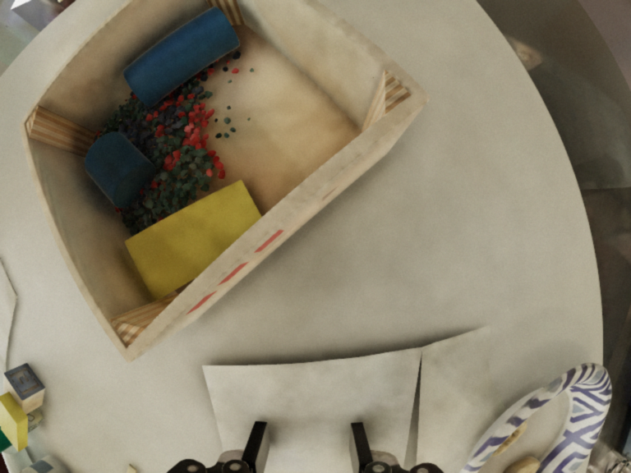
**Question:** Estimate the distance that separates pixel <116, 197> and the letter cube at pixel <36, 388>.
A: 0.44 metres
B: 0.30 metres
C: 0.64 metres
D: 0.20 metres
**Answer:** D

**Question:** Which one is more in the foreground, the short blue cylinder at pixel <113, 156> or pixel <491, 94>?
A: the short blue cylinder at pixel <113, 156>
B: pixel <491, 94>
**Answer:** A

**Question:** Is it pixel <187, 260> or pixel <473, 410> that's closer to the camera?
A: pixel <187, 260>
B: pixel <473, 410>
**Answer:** A

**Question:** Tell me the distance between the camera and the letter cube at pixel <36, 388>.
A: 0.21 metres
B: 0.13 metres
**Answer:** B

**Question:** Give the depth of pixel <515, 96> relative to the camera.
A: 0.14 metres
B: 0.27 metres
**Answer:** A

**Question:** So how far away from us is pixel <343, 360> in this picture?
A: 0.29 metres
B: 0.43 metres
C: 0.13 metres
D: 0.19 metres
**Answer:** C

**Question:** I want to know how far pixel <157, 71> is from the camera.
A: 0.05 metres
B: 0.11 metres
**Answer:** B

